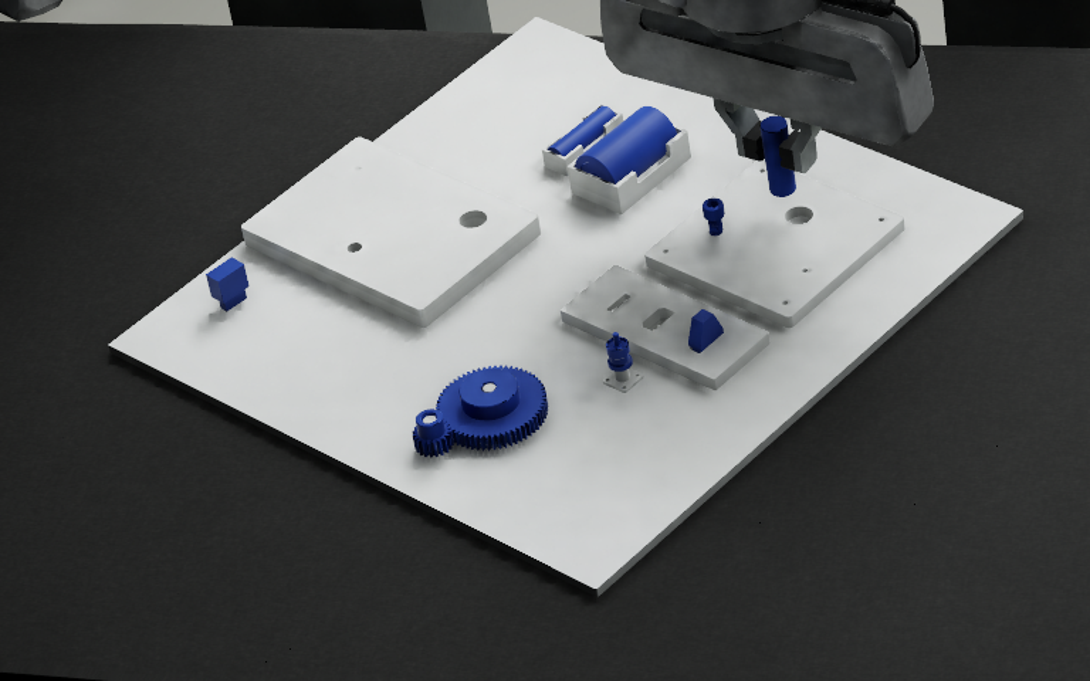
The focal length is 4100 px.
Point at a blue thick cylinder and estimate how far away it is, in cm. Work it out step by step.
Position in the image: (640, 149)
Edges: (612, 130), (644, 171)
Size in pixels = √((644 − 612)² + (171 − 130)²) = 52 px
Actual size ≈ 3.1 cm
Distance = focal length × actual size ÷ size in pixels = 4100 × 3.1 ÷ 52 = 244.4 cm
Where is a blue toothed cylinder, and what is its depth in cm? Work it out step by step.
Position in the image: (432, 441)
Edges: (427, 410), (436, 456)
Size in pixels = √((436 − 427)² + (456 − 410)²) = 47 px
Actual size ≈ 2.7 cm
Distance = focal length × actual size ÷ size in pixels = 4100 × 2.7 ÷ 47 = 235.5 cm
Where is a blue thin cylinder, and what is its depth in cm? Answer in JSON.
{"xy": [584, 131], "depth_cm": 249.1}
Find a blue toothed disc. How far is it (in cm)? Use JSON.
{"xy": [517, 390], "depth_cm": 230.2}
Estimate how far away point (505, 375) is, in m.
2.312
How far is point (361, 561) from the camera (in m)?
2.251
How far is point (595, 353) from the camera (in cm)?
235.0
